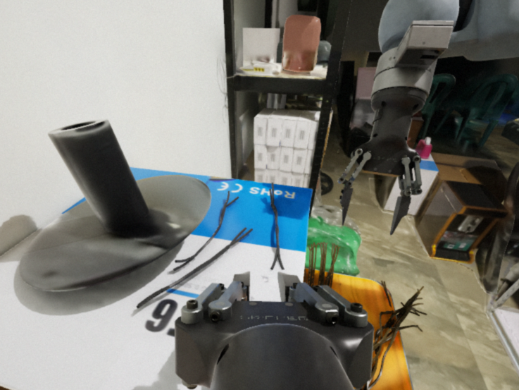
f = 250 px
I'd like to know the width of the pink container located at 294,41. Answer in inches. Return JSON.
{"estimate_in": 5.1}
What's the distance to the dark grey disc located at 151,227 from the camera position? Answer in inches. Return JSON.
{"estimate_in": 11.6}
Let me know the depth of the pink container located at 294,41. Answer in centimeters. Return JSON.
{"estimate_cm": 90.5}
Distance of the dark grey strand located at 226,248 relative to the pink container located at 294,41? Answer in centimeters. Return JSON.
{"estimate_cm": 92.9}
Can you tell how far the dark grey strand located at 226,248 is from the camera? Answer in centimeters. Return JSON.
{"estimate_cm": 31.2}
